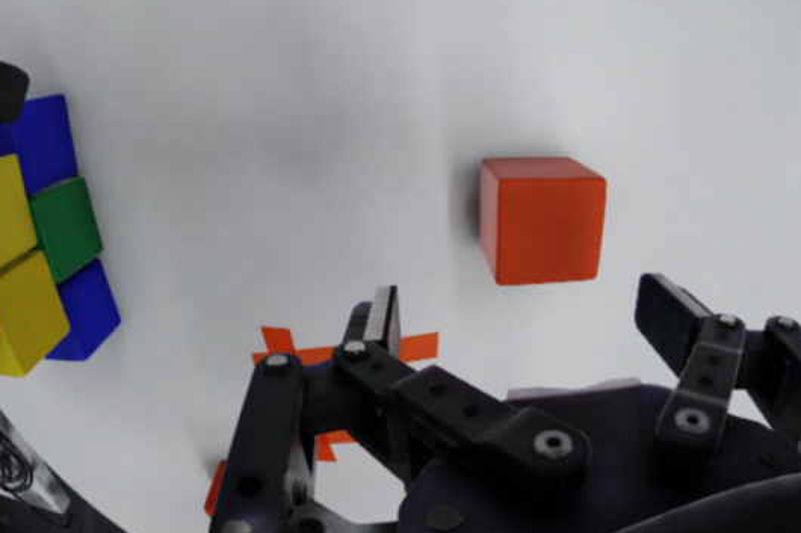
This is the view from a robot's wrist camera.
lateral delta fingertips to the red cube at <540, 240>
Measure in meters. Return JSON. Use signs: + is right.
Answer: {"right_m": 0.016}
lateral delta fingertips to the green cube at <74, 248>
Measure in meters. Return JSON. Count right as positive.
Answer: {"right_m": -0.236}
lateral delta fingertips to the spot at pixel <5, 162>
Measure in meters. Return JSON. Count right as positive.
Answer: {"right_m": -0.243}
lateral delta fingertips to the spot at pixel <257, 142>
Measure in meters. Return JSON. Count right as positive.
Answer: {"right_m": -0.120}
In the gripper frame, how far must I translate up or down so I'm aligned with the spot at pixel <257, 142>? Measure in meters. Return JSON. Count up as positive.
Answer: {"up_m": 0.046}
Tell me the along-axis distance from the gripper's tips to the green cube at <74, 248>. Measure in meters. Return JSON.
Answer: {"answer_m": 0.049}
